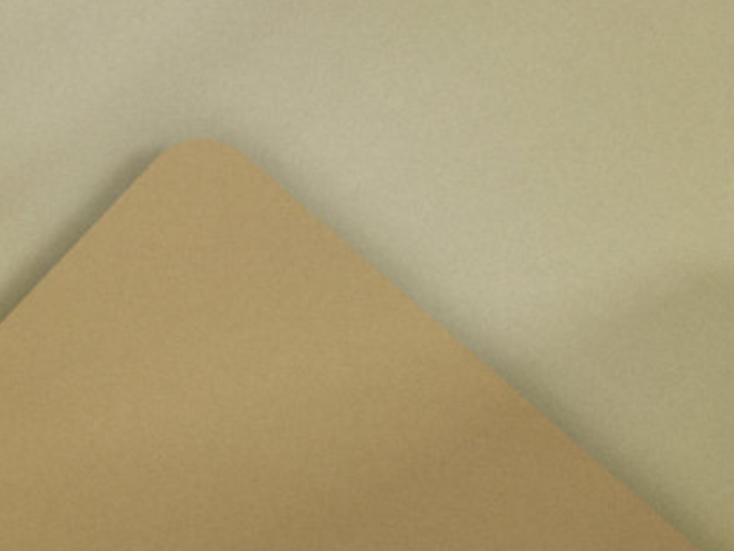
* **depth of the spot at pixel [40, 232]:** 11.1 centimetres.
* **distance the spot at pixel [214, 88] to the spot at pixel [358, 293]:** 1.7 centimetres.
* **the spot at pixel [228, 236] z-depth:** 11.0 centimetres.
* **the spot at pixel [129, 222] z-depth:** 10.9 centimetres.
